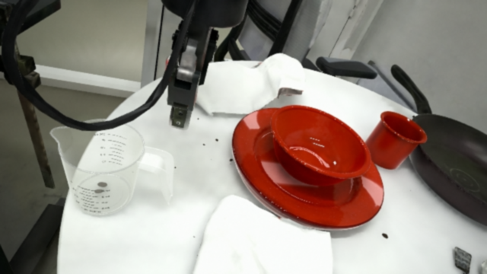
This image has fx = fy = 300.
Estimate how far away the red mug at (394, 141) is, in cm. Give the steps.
Actual span ~ 8.0 cm
Endpoints: (377, 124), (408, 155)
Span in the image = sqrt((408 - 377)**2 + (155 - 124)**2) = 44 px
Distance = focal length * actual span / span in the image = 300 * 8.0 / 44 = 54.5 cm
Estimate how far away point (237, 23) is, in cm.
25.7
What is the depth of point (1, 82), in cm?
150.3
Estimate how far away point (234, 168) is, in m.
0.470
